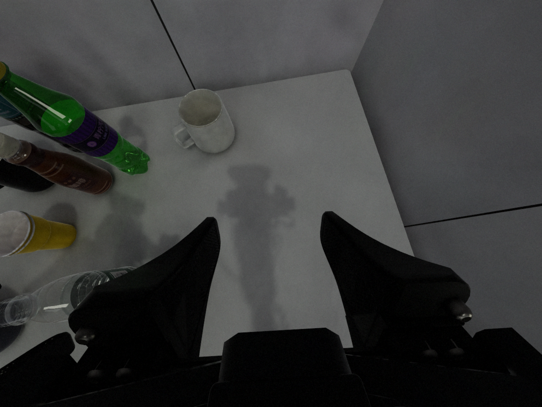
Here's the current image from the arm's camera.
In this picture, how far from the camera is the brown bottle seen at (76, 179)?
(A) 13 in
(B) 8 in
A
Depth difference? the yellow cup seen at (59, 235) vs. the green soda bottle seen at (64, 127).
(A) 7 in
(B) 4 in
B
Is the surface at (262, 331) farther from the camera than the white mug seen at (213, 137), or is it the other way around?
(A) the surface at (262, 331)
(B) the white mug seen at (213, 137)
B
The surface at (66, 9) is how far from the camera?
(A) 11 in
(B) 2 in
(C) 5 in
A
